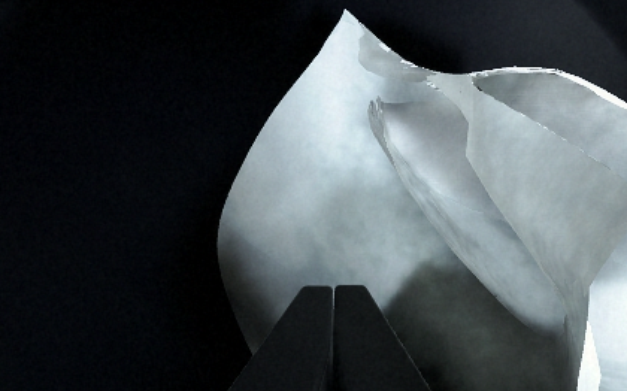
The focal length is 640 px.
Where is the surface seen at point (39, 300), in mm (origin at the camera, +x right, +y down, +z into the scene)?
(-58, 22, 139)

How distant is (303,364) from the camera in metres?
0.069

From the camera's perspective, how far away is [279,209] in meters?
0.110

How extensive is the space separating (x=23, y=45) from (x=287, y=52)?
0.058 m

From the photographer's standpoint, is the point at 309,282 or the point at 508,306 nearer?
the point at 508,306

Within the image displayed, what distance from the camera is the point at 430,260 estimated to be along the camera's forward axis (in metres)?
0.093

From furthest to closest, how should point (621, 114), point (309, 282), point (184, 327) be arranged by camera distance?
point (184, 327), point (309, 282), point (621, 114)

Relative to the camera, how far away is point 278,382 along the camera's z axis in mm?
66

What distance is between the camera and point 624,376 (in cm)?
6.9

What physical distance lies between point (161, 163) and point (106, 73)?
0.024m

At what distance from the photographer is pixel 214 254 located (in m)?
0.138

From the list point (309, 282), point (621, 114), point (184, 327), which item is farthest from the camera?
point (184, 327)

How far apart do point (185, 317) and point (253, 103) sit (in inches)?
1.89

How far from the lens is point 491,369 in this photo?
0.254 ft

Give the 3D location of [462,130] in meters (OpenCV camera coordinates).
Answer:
(0.020, -0.009, 0.084)

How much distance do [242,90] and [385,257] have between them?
2.40 inches

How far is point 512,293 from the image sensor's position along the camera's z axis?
0.249ft

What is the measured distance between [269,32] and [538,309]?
0.093 metres

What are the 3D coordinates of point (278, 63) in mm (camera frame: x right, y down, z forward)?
(-8, -29, 142)

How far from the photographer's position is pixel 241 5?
14.4cm

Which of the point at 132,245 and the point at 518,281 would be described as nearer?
the point at 518,281

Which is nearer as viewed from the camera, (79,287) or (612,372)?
(612,372)

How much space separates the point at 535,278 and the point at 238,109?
86mm
